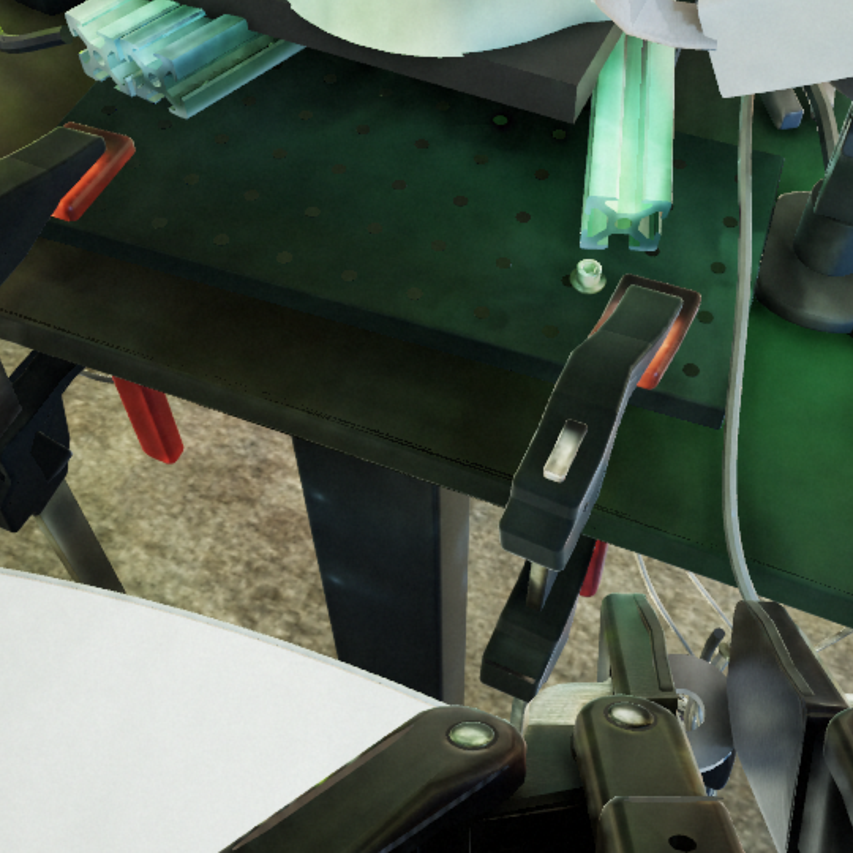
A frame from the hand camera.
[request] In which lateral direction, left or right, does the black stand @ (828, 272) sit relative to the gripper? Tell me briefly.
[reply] The black stand @ (828, 272)? right.
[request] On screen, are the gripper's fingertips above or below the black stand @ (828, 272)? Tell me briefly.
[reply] The gripper's fingertips appear below the black stand @ (828, 272) in the photo.
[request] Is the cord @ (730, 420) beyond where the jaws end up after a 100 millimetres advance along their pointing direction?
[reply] Yes
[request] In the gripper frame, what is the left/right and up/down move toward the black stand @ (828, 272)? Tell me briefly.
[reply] You'd move 92 millimetres to the right and 34 millimetres up.
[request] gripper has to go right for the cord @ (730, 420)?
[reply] Yes
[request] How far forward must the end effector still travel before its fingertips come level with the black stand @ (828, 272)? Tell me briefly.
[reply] The black stand @ (828, 272) is 245 millimetres ahead.
